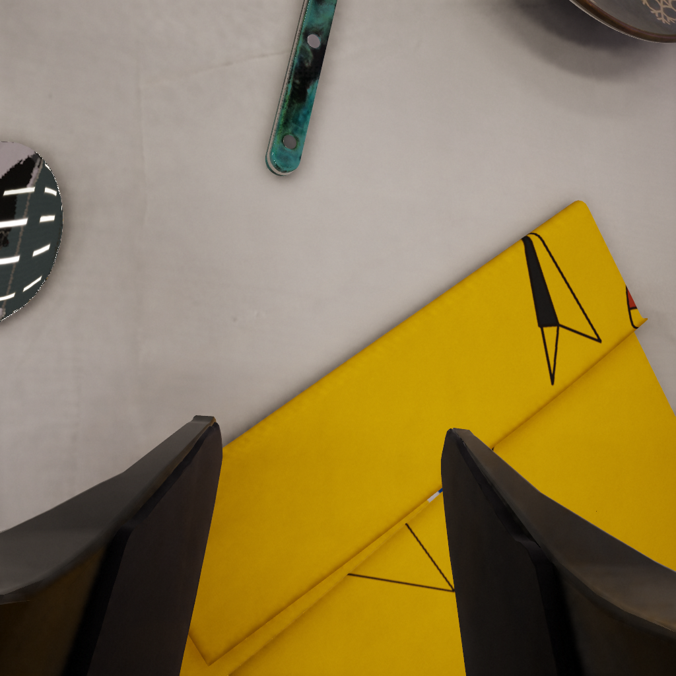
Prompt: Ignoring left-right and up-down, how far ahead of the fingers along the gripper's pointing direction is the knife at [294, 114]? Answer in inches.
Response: 7.1 inches

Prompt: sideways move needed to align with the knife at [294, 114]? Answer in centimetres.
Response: left: 2.3 centimetres

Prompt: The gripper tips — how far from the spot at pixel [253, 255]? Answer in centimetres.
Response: 15.8 centimetres

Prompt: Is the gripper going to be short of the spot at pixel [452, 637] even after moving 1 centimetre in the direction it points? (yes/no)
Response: yes

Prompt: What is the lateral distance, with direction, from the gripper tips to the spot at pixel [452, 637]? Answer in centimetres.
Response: right: 4.9 centimetres

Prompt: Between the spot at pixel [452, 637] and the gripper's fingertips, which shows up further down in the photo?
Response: the spot at pixel [452, 637]

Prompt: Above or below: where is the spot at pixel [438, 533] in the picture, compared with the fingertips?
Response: below

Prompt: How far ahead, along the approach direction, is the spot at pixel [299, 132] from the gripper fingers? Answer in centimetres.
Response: 17.4 centimetres

